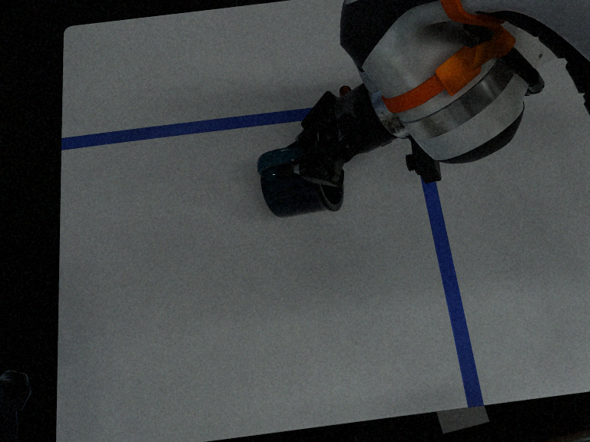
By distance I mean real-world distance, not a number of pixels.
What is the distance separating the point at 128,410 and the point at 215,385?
13.2cm

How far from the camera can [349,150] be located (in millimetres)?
572

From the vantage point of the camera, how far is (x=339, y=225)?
2.585 feet

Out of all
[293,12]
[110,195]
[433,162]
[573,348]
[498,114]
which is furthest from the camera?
[293,12]

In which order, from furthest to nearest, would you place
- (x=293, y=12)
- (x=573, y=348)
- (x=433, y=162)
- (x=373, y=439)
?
(x=373, y=439), (x=293, y=12), (x=573, y=348), (x=433, y=162)

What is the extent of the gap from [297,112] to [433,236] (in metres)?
0.32

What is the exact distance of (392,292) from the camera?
2.470ft

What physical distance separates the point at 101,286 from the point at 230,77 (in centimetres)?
43.0

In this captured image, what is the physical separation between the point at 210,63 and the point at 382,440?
0.89m

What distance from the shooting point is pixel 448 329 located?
0.73 meters

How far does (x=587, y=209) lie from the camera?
30.86 inches

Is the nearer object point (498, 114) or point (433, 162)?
point (498, 114)

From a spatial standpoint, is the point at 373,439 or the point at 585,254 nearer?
the point at 585,254

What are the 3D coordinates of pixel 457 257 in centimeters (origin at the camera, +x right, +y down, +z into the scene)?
(25.9, 5.8, 76.6)

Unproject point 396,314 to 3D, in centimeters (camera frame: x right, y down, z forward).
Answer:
(15.6, 14.4, 74.3)

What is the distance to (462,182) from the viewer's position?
0.80 metres

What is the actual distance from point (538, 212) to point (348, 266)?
0.33 m

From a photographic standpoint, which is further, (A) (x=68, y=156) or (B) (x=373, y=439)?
(B) (x=373, y=439)

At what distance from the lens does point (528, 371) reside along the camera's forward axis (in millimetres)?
713

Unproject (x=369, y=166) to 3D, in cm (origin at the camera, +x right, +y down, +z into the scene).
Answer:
(12.6, -9.2, 81.7)

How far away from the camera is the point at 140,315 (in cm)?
75.3

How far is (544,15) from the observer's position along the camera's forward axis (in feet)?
0.83

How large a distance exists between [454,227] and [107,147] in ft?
2.00
